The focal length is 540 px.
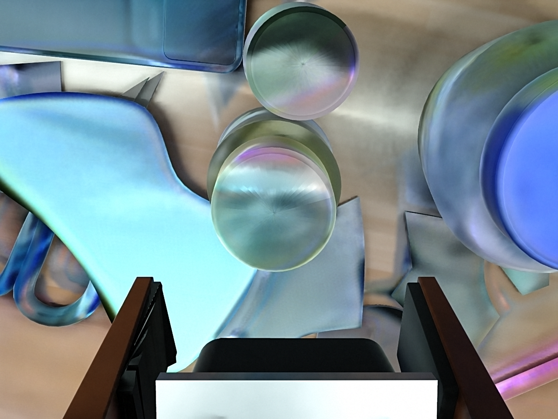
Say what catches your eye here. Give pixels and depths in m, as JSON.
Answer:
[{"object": "blue handled scissors", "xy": [28, 239], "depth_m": 0.274}]

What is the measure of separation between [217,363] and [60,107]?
0.725 feet

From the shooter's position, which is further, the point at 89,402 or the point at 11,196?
the point at 11,196

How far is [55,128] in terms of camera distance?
25.2 cm

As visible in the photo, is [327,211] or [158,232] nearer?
[327,211]

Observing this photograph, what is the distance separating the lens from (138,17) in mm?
244

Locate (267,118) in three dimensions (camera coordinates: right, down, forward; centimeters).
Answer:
(-0.5, -3.8, 22.7)

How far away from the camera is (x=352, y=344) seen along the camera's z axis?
67 mm

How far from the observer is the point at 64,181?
0.260 m

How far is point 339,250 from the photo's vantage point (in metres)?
0.285

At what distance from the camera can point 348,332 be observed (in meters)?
0.300

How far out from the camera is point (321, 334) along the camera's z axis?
30.0cm

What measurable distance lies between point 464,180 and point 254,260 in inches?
3.43

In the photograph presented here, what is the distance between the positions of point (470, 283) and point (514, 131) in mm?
129

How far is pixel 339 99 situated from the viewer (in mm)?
186

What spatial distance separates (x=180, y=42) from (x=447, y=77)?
0.120m

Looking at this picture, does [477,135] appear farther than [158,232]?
No

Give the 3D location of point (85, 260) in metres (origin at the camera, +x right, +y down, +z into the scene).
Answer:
(-0.098, 0.026, 0.273)
